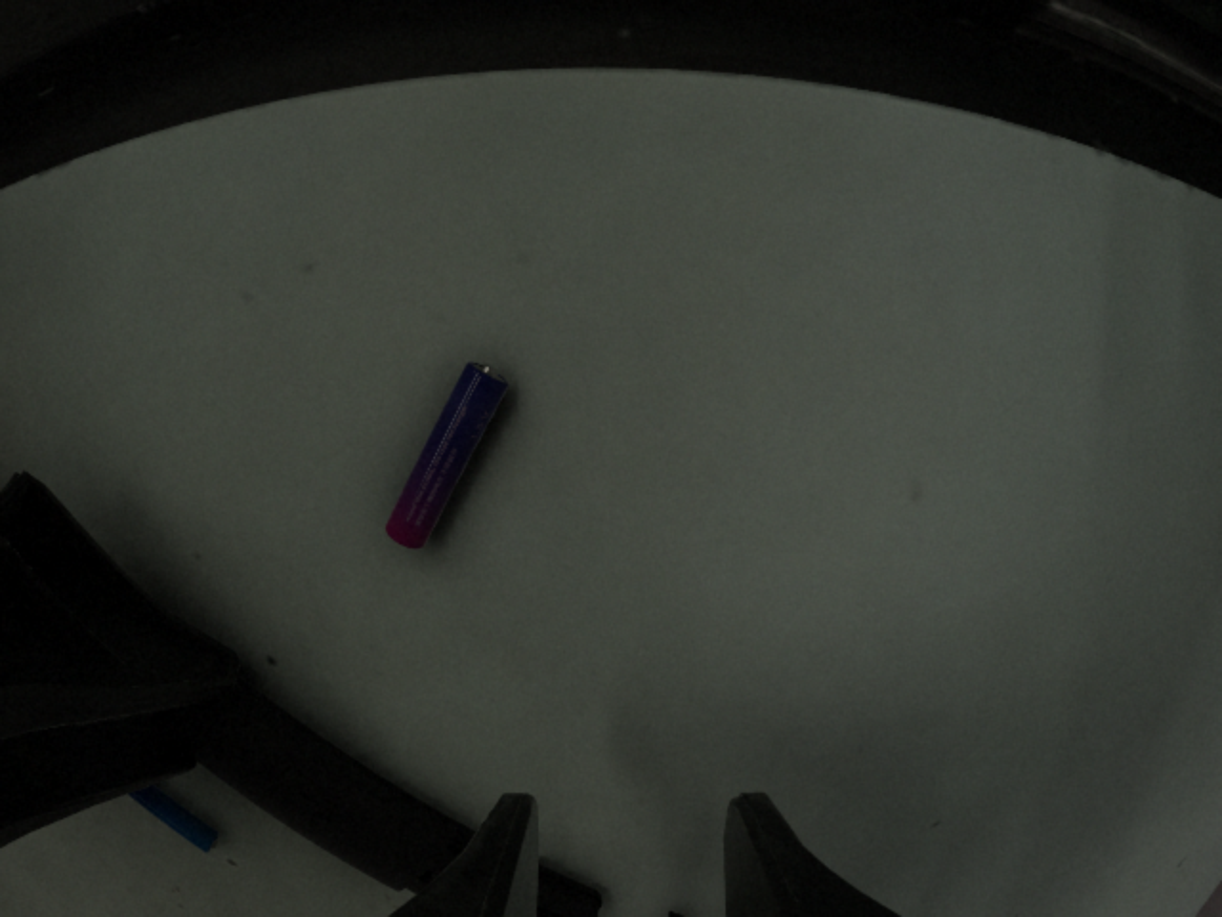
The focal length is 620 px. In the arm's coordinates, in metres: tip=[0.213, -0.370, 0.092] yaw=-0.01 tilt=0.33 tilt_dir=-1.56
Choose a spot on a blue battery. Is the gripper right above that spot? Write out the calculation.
Blue battery: pixel (151, 793)
Where the gripper would land: (624, 713)
Gap right in the image ≈ -0.168 m
Gap up in the image ≈ -0.054 m
Image right, in the arm's axes = (cos(yaw), sin(yaw)) = (cos(-0.01), sin(-0.01)) = (1.000, -0.010)
Image up, in the arm's axes = (-sin(yaw), cos(yaw)) = (0.010, 1.000)
Move = gap right · image right + gap up · image up = -0.168 · (1.000, -0.010) + (-0.054) · (0.010, 1.000) = (-0.169, -0.052) m
New position = tip + move = (0.213, -0.370) + (-0.169, -0.052) = (0.044, -0.422) m
Distance to move = √((-0.169)² + (-0.052)²) = 0.177 m
Lined up (within 0.02 m)? 0.177 ≥ 0.02, so no
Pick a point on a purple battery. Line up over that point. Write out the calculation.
Purple battery: pixel (484, 386)
Where the gripper would land: (624, 713)
Gap right in the image ≈ -0.029 m
Gap up in the image ≈ 0.086 m
Image right, in the arm's axes = (cos(yaw), sin(yaw)) = (cos(-0.01), sin(-0.01)) = (1.000, -0.010)
Image up, in the arm's axes = (-sin(yaw), cos(yaw)) = (0.010, 1.000)
Move = gap right · image right + gap up · image up = -0.029 · (1.000, -0.010) + 0.086 · (0.010, 1.000) = (-0.028, 0.086) m
New position = tip + move = (0.213, -0.370) + (-0.028, 0.086) = (0.185, -0.284) m
Distance to move = √((-0.028)² + 0.086²) = 0.090 m
Lined up before moving (within 0.02 m)? 0.090 ≥ 0.02, so no
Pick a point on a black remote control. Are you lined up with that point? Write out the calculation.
Black remote control: pixel (233, 742)
Where the gripper would land: (624, 713)
Gap right in the image ≈ -0.109 m
Gap up in the image ≈ -0.010 m
Image right, in the arm's axes = (cos(yaw), sin(yaw)) = (cos(-0.01), sin(-0.01)) = (1.000, -0.010)
Image up, in the arm's axes = (-sin(yaw), cos(yaw)) = (0.010, 1.000)
Move = gap right · image right + gap up · image up = -0.109 · (1.000, -0.010) + (-0.010) · (0.010, 1.000) = (-0.109, -0.009) m
New position = tip + move = (0.213, -0.370) + (-0.109, -0.009) = (0.104, -0.379) m
Distance to move = √((-0.109)² + (-0.009)²) = 0.109 m
Lined up (within 0.02 m)? 0.109 ≥ 0.02, so no
